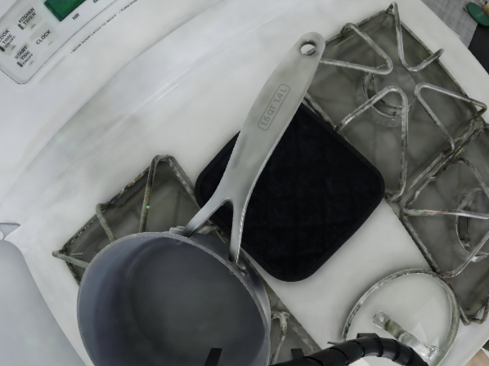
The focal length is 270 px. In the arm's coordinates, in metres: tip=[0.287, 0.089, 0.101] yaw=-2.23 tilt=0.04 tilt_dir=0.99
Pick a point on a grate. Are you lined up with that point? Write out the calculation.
Grate: at (283, 332)
Going straight down, the gripper lands at: (262, 312)
Error right in the picture ≈ 0.021 m
Error up in the picture ≈ -0.027 m
Picture right, in the arm's axes = (cos(yaw), sin(yaw)) = (cos(-2.23), sin(-2.23)) = (-0.612, -0.790)
Picture up, in the arm's axes = (-sin(yaw), cos(yaw)) = (0.790, -0.612)
Move = error right * picture right + error up * picture up = 0.021 * (-0.612, -0.790) + (-0.027) * (0.790, -0.612) = (-0.034, 0.000) m
Goal = tip + move = (0.287, 0.089) + (-0.034, 0.000) = (0.253, 0.089) m
Length of the move = sqrt((-0.034)^2 + 0.000^2) = 0.034 m
Lined up (within 0.02 m)? 0.034 >= 0.02, so no
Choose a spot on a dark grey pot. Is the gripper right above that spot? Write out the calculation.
Dark grey pot: at (177, 319)
Going straight down, the gripper lands at: (262, 312)
Error right in the picture ≈ -0.091 m
Error up in the picture ≈ -0.016 m
Picture right, in the arm's axes = (cos(yaw), sin(yaw)) = (cos(-2.23), sin(-2.23)) = (-0.612, -0.790)
Picture up, in the arm's axes = (-sin(yaw), cos(yaw)) = (0.790, -0.612)
Move = error right * picture right + error up * picture up = -0.091 * (-0.612, -0.790) + (-0.016) * (0.790, -0.612) = (0.043, 0.082) m
Goal = tip + move = (0.287, 0.089) + (0.043, 0.082) = (0.330, 0.171) m
Length of the move = sqrt(0.043^2 + 0.082^2) = 0.093 m
Lined up (within 0.02 m)? 0.093 >= 0.02, so no
